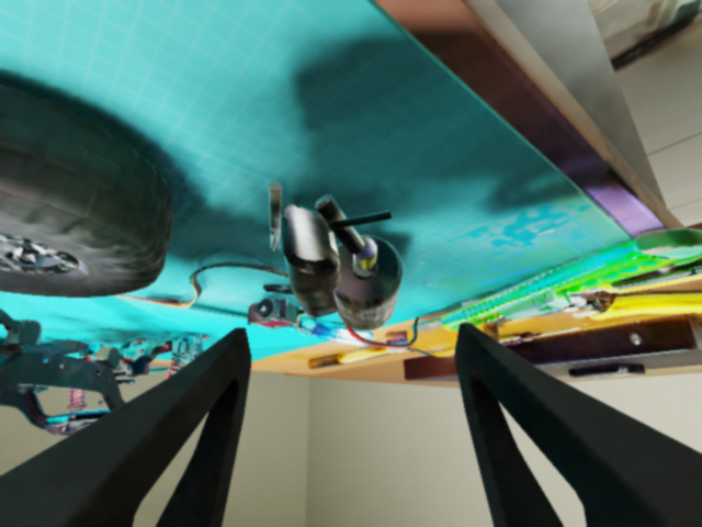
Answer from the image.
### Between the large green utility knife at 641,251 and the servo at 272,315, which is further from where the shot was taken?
servo

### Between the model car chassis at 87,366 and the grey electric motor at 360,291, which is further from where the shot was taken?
model car chassis

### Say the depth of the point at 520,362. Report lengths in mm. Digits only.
85

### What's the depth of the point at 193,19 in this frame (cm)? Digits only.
7.1

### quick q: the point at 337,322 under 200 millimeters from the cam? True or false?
false

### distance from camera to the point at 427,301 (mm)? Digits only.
240

